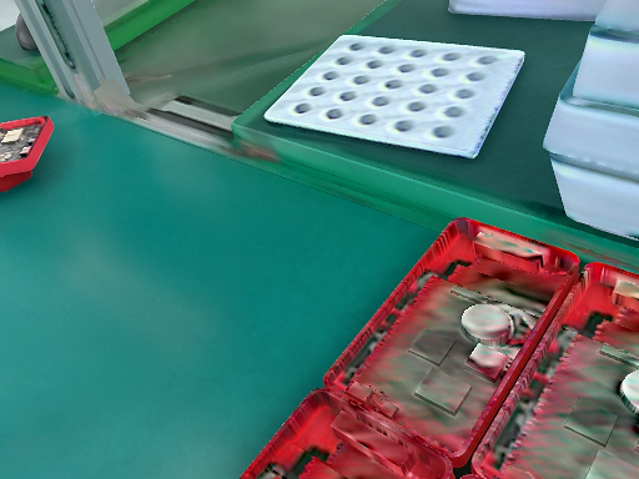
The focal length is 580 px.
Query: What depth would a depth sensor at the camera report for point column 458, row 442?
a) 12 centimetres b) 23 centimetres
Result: b) 23 centimetres
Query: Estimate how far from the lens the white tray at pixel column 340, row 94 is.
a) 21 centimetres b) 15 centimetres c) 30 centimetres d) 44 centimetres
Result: d) 44 centimetres
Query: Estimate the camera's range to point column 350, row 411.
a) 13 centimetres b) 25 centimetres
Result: b) 25 centimetres
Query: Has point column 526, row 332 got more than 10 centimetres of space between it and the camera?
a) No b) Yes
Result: b) Yes
